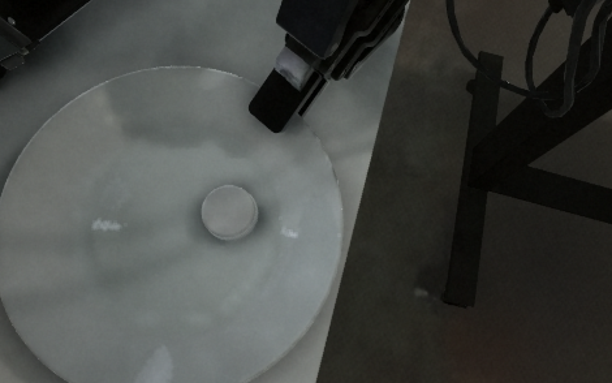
Prompt: how much further is the point at (258, 73) than the point at (254, 272) from the cam
[cm] Round it. Format: JSON
Response: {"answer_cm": 5}

Prompt: Work out how far the plate near (124, 215) is from the camera's viewpoint. [cm] Round it. Format: JSON
Response: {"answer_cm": 24}

Prompt: What's the range from the camera to the point at (201, 100) in cm? Round it. Format: JSON
Response: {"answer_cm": 24}

Prompt: Out of the point at (137, 257) and the point at (435, 151), which one is the farther away? Format: JSON
Response: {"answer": "point at (435, 151)"}

Prompt: I want to know how far the small cap near (229, 201) is from the camera. [cm] Round it. Format: JSON
Response: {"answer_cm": 23}

